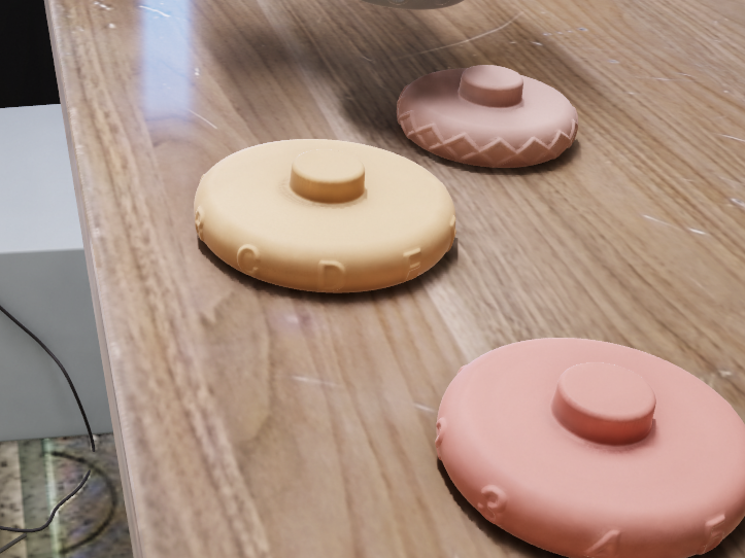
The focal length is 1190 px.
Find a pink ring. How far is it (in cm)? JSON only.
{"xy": [504, 127], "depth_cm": 47.7}
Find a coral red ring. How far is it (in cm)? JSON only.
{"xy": [663, 486], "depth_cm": 29.8}
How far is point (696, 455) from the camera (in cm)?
30.9
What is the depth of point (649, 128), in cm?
52.6
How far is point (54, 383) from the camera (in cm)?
163.2
